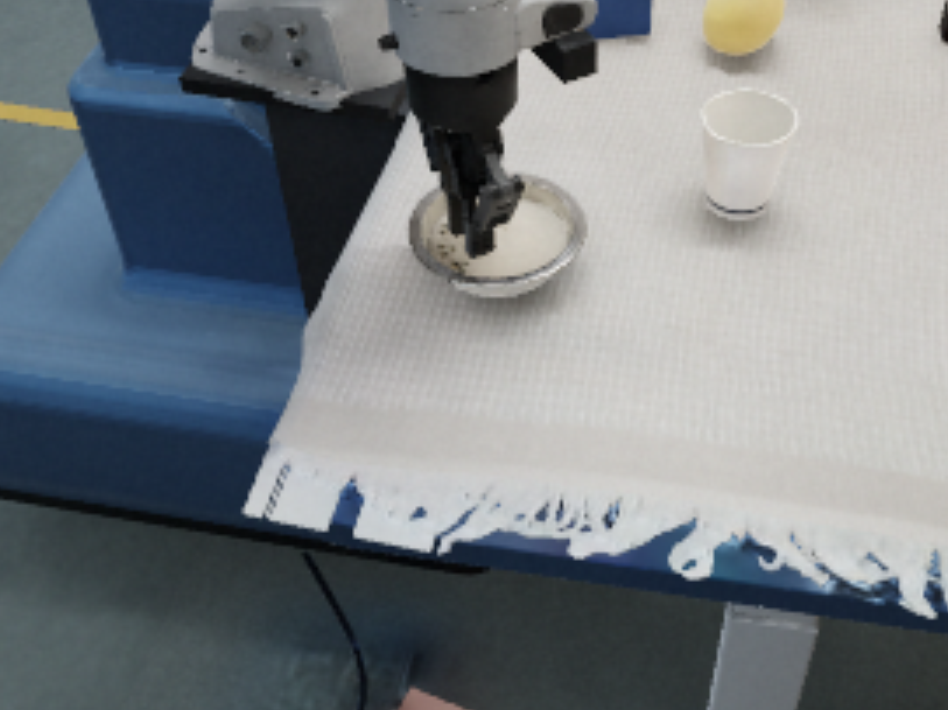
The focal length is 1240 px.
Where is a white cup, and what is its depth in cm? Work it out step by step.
Pixel: (750, 169)
Opposite edges: (748, 88), (748, 220)
Size in the image = 220 − 88 = 132 px
True size ≈ 10.5 cm
Distance from the camera = focal length × true size / size in the image = 1240 × 10.5 / 132 = 98.6 cm
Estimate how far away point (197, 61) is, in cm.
114.8
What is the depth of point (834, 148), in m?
1.07
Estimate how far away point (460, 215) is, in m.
0.92
